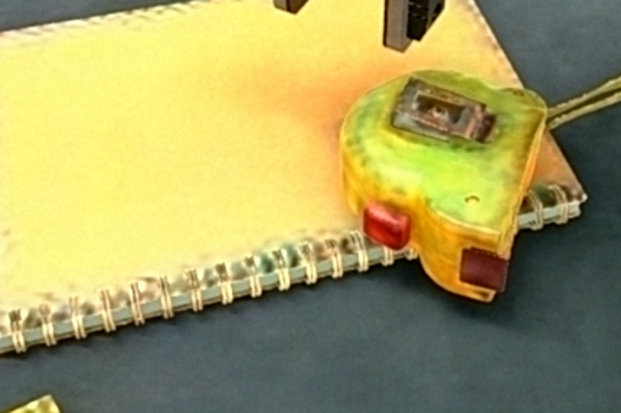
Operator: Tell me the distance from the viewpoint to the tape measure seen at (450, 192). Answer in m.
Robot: 0.376
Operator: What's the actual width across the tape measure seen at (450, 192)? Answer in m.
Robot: 0.063
